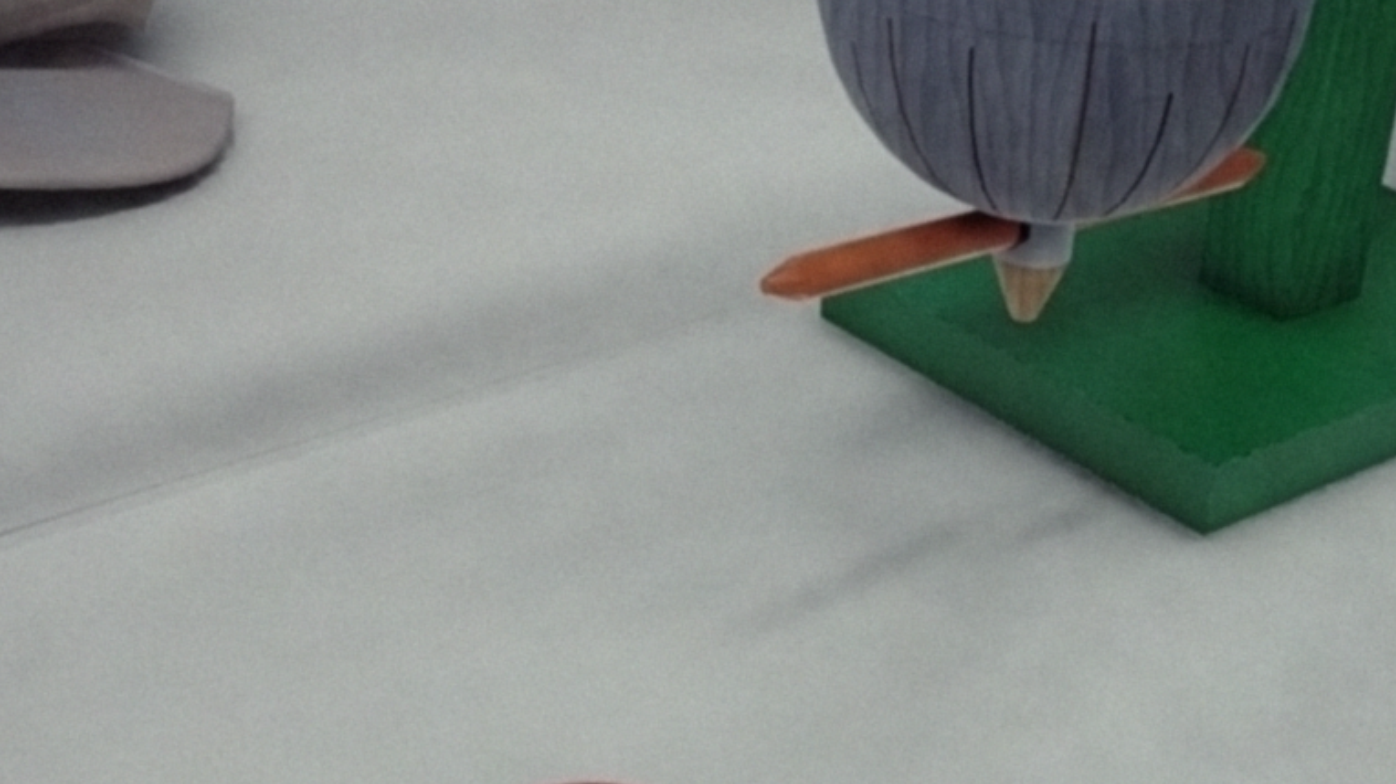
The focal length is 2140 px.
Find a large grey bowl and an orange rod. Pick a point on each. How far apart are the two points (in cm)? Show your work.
Large grey bowl: at (1179, 30), depth: about 29.4 cm
Orange rod: at (850, 260), depth: about 32.1 cm
Offset across the image: about 5.3 cm
Depth offset = 32.1 - 29.4 = 2.7 cm
Total distance = sqrt(offset across the image^2 + depth offset^2) = sqrt(5.3^2 + 2.7^2) = 5.9 cm
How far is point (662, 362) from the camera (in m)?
0.465
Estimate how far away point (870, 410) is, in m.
0.453
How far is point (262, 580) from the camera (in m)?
0.382
